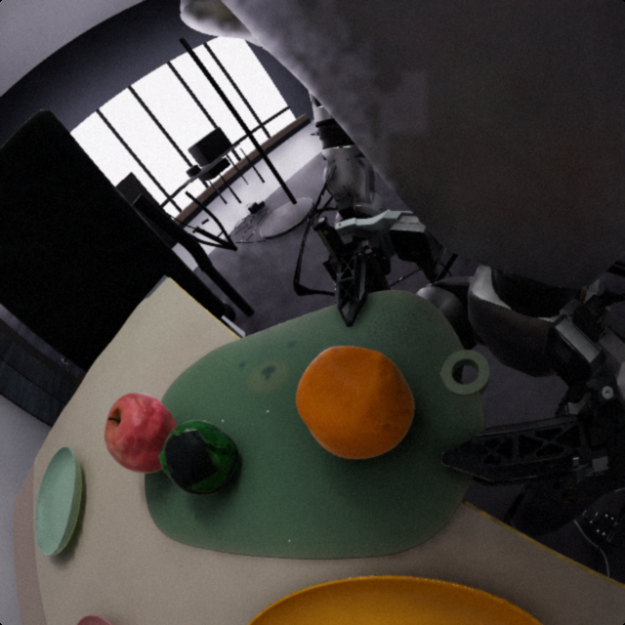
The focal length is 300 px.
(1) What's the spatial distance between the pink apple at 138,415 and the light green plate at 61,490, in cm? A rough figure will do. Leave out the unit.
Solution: 34
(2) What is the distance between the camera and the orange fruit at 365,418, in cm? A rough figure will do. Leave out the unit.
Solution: 14
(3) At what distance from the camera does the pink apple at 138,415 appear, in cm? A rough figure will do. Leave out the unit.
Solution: 22
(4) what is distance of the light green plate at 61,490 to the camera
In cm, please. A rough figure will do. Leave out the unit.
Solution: 31
